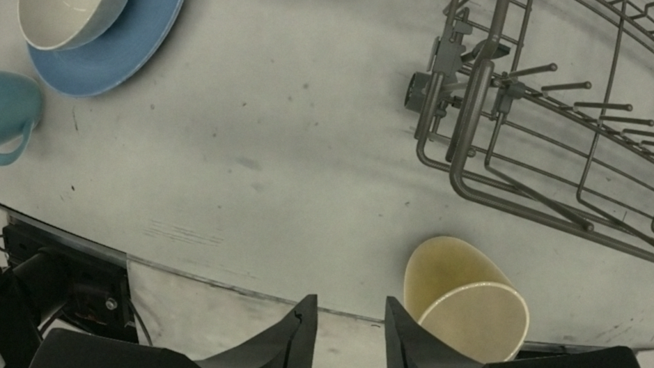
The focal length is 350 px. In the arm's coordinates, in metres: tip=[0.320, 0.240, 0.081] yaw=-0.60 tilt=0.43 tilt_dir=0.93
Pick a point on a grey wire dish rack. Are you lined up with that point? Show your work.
Grey wire dish rack: pixel (433, 100)
Spot straight below the gripper: (350, 193)
Gap right in the image: about 0.044 m
Gap up in the image: about 0.074 m
Image right, in the arm's axes = (cos(yaw), sin(yaw)) = (cos(-0.60), sin(-0.60)) = (0.825, -0.565)
Image up, in the arm's axes = (-sin(yaw), cos(yaw)) = (0.565, 0.825)
Move = gap right * image right + gap up * image up = 0.044 * (0.825, -0.565) + 0.074 * (0.565, 0.825) = (0.078, 0.036) m
Target = tip + move = (0.320, 0.240) + (0.078, 0.036) = (0.398, 0.276) m
Distance to move = sqrt(0.078^2 + 0.036^2) = 0.086 m
Lined up (within 0.02 m)? 0.086 >= 0.02, so no
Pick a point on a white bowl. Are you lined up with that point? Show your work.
White bowl: pixel (58, 12)
Spot straight below the gripper: (350, 193)
Gap right in the image: about -0.260 m
Gap up in the image: about 0.184 m
Image right, in the arm's axes = (cos(yaw), sin(yaw)) = (cos(-0.60), sin(-0.60)) = (0.825, -0.565)
Image up, in the arm's axes = (-sin(yaw), cos(yaw)) = (0.565, 0.825)
Move = gap right * image right + gap up * image up = -0.260 * (0.825, -0.565) + 0.184 * (0.565, 0.825) = (-0.111, 0.299) m
Target = tip + move = (0.320, 0.240) + (-0.111, 0.299) = (0.209, 0.539) m
Distance to move = sqrt((-0.111)^2 + 0.299^2) = 0.319 m
Lined up (within 0.02 m)? 0.319 >= 0.02, so no
